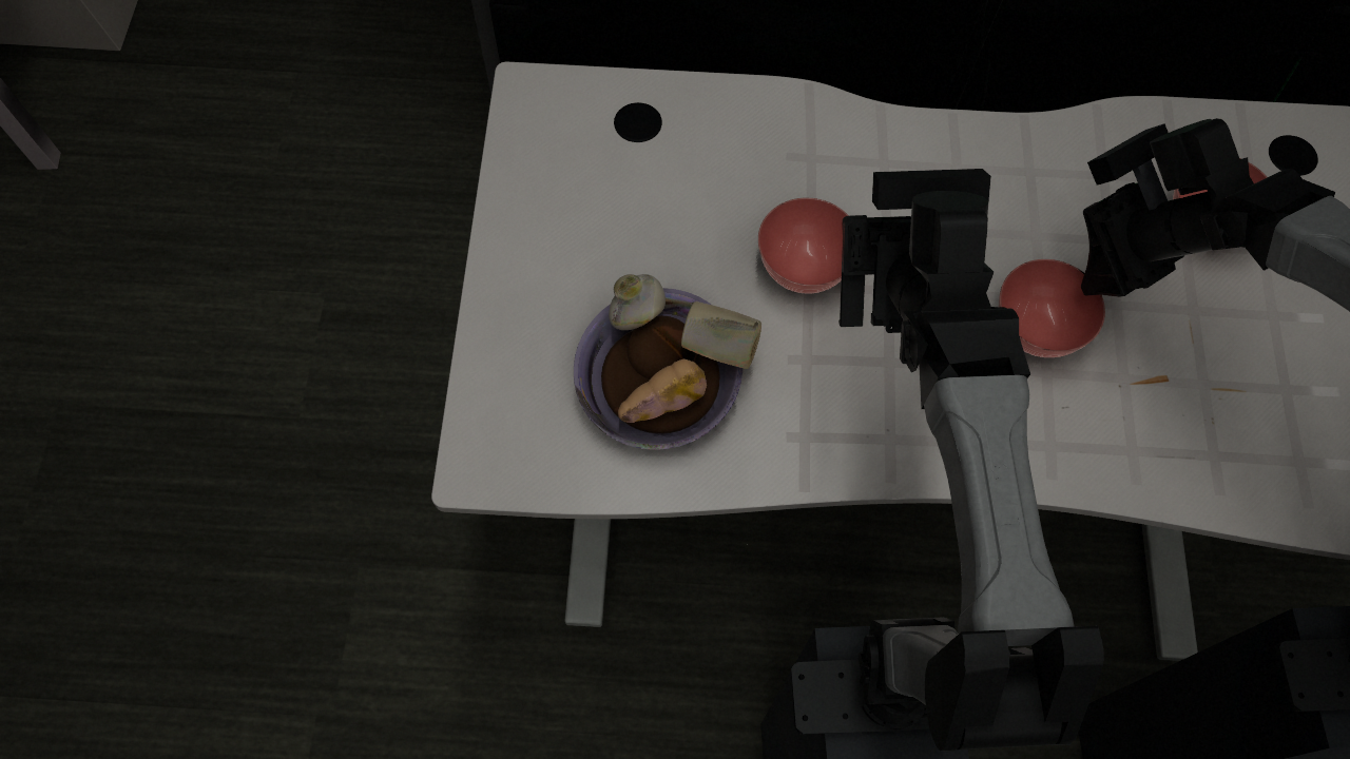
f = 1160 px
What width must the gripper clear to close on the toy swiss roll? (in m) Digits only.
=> 0.06
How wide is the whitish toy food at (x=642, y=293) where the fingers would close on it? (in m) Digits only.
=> 0.06
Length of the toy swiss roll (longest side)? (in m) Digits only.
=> 0.08
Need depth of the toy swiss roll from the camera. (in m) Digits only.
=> 1.24
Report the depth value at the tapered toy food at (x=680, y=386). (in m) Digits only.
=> 1.23
